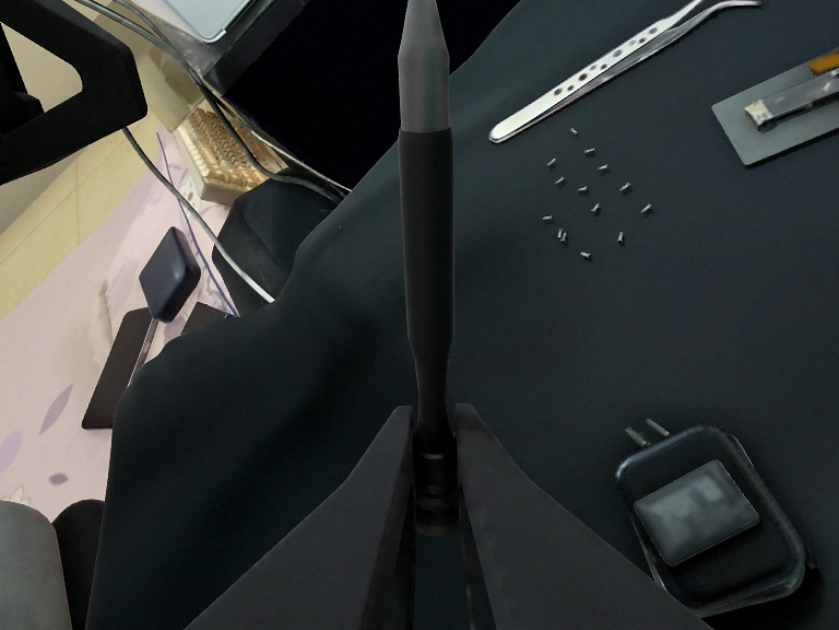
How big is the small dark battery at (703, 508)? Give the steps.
Actual size ≈ 2.5 cm
Edge pixels: (651, 537), (739, 489)
Size in the image = √((739 - 651)² + (537 - 489)²) = 100 px
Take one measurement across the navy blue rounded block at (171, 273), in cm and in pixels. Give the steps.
Actual size ≈ 9.4 cm
Edge pixels: (149, 309), (190, 246)
Size in the image = √((190 - 149)² + (309 - 246)²) = 75 px
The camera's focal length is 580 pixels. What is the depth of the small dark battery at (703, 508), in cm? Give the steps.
Distance from the camera = focal length · actual size / size in the image = 580 · 2.5 / 100 = 14.5 cm
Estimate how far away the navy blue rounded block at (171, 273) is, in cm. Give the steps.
Distance from the camera = focal length · actual size / size in the image = 580 · 9.4 / 75 = 72.7 cm
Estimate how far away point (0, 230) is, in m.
1.49
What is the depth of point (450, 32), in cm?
36.7
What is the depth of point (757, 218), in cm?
19.6
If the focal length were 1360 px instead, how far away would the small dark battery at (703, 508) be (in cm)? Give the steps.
Distance from the camera = focal length · actual size / size in the image = 1360 · 2.5 / 100 = 34.0 cm
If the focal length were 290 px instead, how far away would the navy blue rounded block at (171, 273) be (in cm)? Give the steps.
Distance from the camera = focal length · actual size / size in the image = 290 · 9.4 / 75 = 36.3 cm
